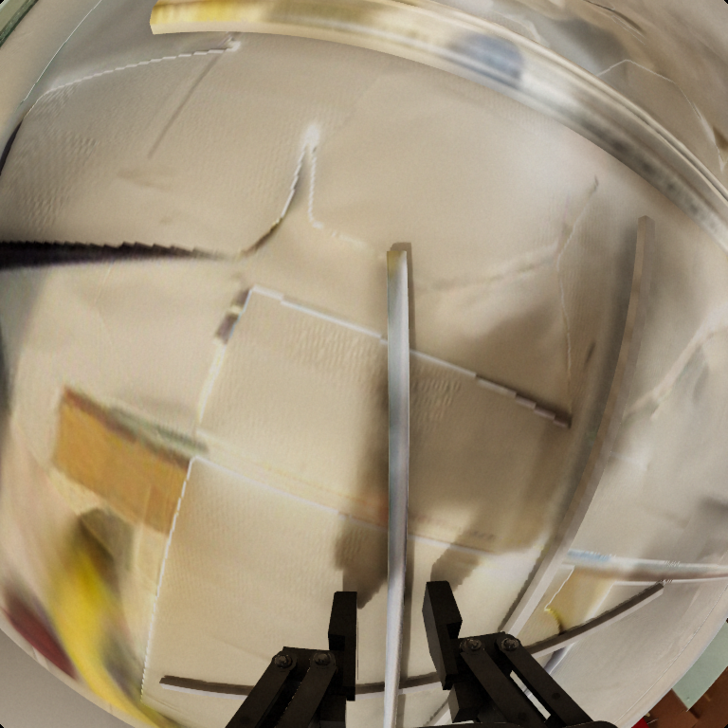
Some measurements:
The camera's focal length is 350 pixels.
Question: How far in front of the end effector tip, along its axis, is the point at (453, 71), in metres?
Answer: 0.018 metres

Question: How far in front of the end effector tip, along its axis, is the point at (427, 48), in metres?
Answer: 0.014 metres

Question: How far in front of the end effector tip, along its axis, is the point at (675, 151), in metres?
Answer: 0.009 metres

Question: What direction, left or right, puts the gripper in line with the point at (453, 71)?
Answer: Right

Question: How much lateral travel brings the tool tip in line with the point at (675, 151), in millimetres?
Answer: Right: 117 millimetres

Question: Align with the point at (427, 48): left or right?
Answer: Right

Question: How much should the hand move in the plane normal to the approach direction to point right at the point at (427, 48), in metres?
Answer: Right: 0.013 metres; up: 0.186 metres

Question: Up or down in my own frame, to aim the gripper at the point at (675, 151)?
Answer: Up

